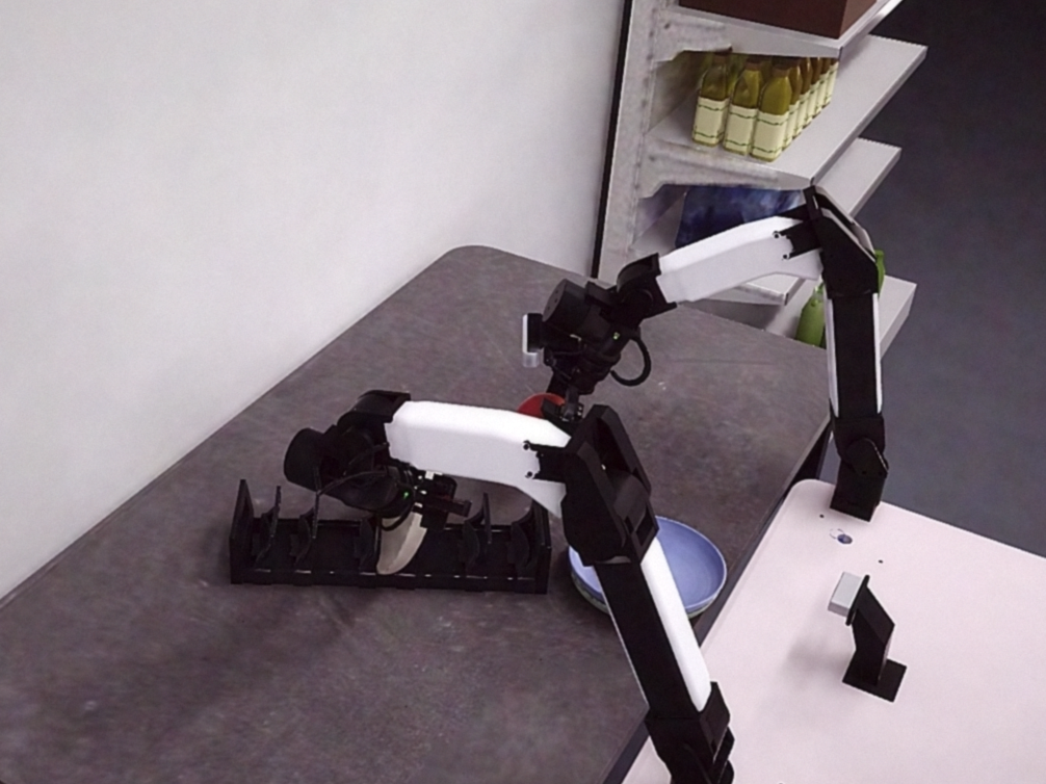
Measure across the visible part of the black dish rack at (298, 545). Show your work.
Real size: about 40.8 cm
Edges: (230, 531), (552, 544)
Apparent size = sqrt((552 - 230)^2 + (544 - 531)^2) = 322 px
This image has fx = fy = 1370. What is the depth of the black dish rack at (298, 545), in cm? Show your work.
Distance from the camera = focal length * real size / apparent size = 1370 * 40.8 / 322 = 173.6 cm
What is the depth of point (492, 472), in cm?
129.7
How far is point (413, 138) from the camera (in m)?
2.244
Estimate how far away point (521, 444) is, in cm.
126.2
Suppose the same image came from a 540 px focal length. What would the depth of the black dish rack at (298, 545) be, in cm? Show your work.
Distance from the camera = focal length * real size / apparent size = 540 * 40.8 / 322 = 68.4 cm
